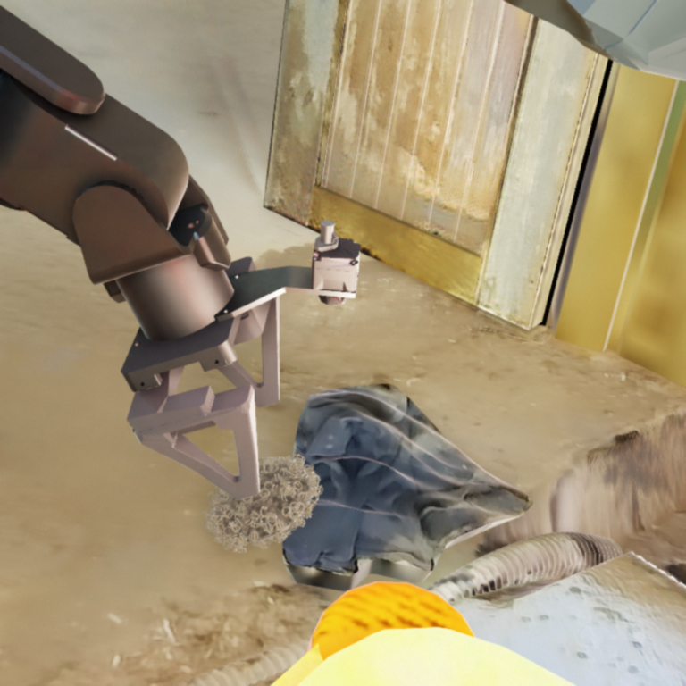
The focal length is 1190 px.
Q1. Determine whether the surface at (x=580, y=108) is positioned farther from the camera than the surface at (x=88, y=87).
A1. yes

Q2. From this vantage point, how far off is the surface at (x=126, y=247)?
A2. 0.623m

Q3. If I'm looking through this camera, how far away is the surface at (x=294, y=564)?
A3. 0.711m

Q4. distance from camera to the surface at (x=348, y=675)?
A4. 0.289m

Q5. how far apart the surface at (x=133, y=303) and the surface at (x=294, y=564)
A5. 0.184m

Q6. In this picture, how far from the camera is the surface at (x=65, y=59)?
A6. 0.622m

